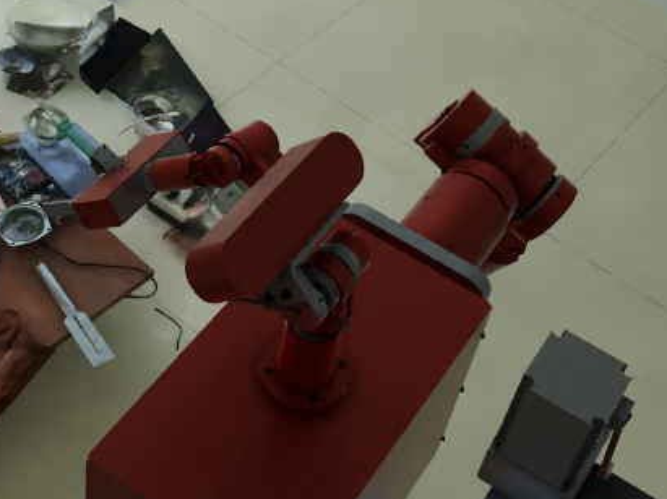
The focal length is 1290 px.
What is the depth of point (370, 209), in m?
1.105
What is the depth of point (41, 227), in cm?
214.3
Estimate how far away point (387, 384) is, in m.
0.959
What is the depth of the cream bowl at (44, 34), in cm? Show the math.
Physical span ≈ 17.1 cm
Edge pixels: (6, 25), (88, 25)
Span in the image = 88 - 6 = 82 px
Depth = focal length × physical span / span in the image = 1290 × 17.1 / 82 = 269.0 cm
